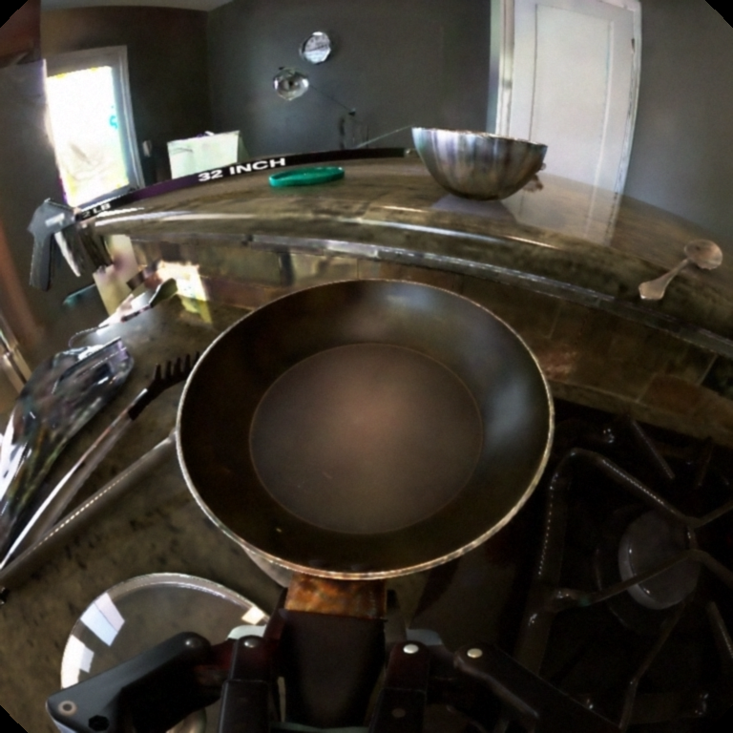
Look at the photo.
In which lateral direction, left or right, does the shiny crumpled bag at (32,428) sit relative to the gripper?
left
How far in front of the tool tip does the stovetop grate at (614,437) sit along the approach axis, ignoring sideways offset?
0.11 meters
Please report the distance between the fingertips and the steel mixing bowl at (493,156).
0.29 meters
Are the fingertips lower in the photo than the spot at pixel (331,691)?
no
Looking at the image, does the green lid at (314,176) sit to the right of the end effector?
no
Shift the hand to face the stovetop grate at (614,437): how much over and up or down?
right 0.22 meters; up 0.05 meters
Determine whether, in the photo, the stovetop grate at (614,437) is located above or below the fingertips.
above
